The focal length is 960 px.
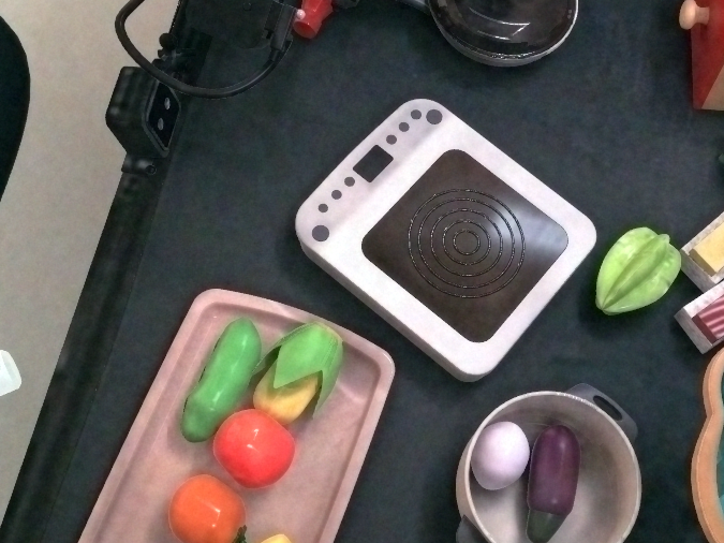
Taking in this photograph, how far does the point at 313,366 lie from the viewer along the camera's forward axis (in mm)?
627

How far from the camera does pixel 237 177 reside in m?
0.724

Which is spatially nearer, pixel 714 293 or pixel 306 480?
pixel 306 480

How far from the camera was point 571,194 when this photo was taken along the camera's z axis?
73.4cm

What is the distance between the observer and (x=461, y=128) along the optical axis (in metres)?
0.712

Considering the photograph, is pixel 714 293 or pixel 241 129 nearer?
pixel 714 293

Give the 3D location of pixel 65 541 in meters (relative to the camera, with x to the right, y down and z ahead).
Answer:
(-0.187, 0.171, 0.623)

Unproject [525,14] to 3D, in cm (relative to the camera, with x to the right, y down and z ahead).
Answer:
(12.5, -19.7, 73.6)

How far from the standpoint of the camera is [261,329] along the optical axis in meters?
0.678

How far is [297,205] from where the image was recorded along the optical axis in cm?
71.8

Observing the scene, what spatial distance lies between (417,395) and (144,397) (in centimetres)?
18.5

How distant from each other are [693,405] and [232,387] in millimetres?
325

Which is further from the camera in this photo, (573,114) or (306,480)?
(573,114)

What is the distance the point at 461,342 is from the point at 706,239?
0.658 feet

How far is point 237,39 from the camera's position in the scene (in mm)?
573

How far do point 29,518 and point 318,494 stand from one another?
0.183 metres

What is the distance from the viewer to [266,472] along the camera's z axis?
60.2 cm

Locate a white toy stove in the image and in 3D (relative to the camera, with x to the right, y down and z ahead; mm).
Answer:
[387,222], at (18, -34, 679)
